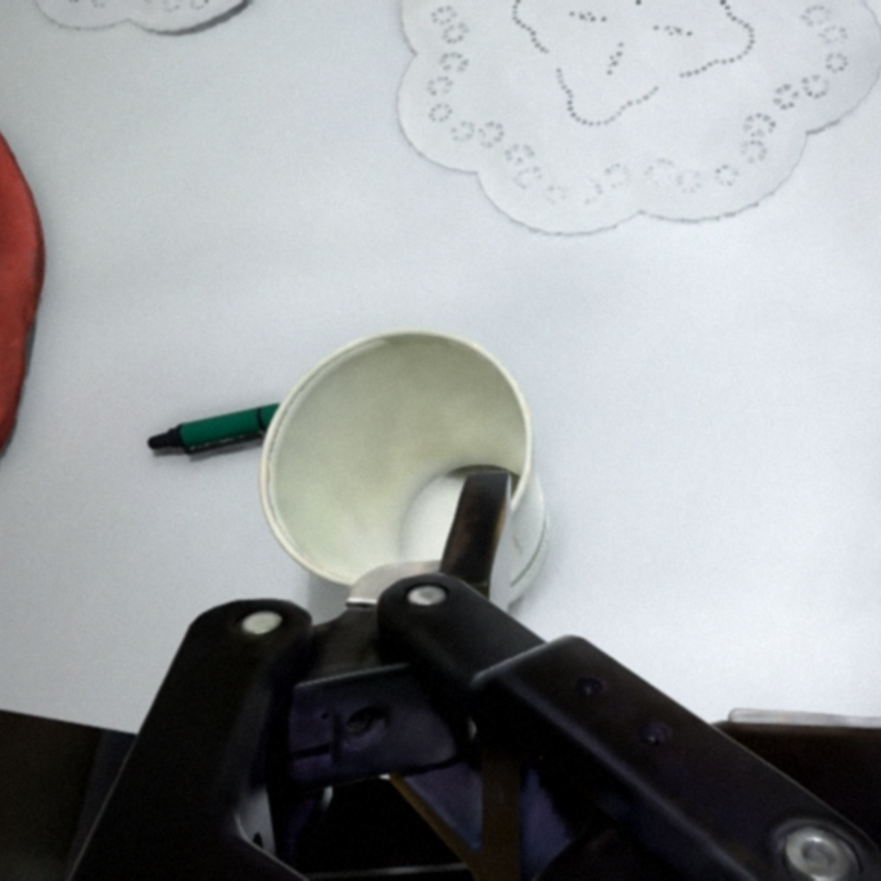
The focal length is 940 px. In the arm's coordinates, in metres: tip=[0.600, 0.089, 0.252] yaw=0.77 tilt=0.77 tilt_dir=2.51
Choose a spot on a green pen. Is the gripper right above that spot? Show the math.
Green pen: at (188, 435)
Where the gripper would land: (739, 658)
Gap right in the picture ~ -0.239 m
Gap up in the picture ~ 0.097 m
Picture right, in the arm's axes = (cos(yaw), sin(yaw)) = (cos(0.77), sin(0.77)) = (0.718, 0.696)
Picture up, in the arm's axes = (-sin(yaw), cos(yaw)) = (-0.696, 0.718)
Move = gap right * picture right + gap up * picture up = -0.239 * (0.718, 0.696) + 0.097 * (-0.696, 0.718) = (-0.239, -0.097) m
Goal = tip + move = (0.600, 0.089) + (-0.239, -0.097) = (0.361, -0.008) m
Length of the move = sqrt((-0.239)**2 + (-0.097)**2) = 0.258 m
Lined up (within 0.02 m)? 0.258 >= 0.02, so no
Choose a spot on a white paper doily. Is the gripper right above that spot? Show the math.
White paper doily: at (511, 71)
Where the gripper would land: (739, 658)
Gap right in the picture ~ -0.103 m
Gap up in the picture ~ 0.296 m
Picture right, in the arm's axes = (cos(yaw), sin(yaw)) = (cos(0.77), sin(0.77)) = (0.718, 0.696)
Picture up, in the arm's axes = (-sin(yaw), cos(yaw)) = (-0.696, 0.718)
Move = gap right * picture right + gap up * picture up = -0.103 * (0.718, 0.696) + 0.296 * (-0.696, 0.718) = (-0.280, 0.141) m
Goal = tip + move = (0.600, 0.089) + (-0.280, 0.141) = (0.320, 0.230) m
Length of the move = sqrt((-0.280)**2 + 0.141**2) = 0.313 m
Lined up (within 0.02 m)? 0.313 >= 0.02, so no
